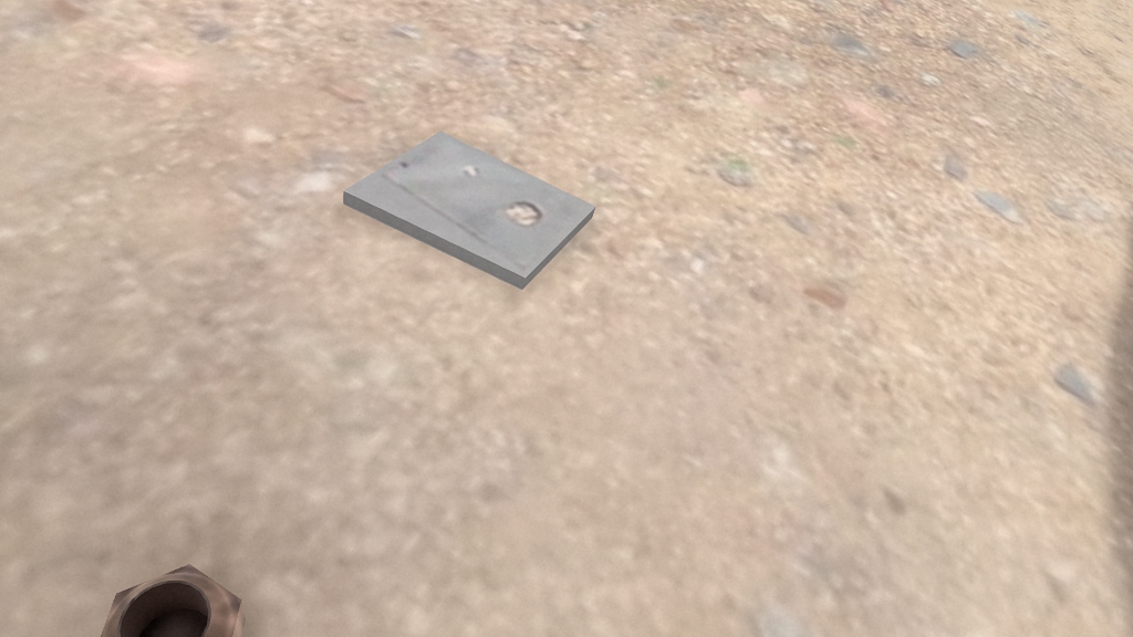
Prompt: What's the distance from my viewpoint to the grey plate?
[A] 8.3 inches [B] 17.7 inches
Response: A

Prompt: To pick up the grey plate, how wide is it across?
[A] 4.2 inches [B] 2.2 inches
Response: B

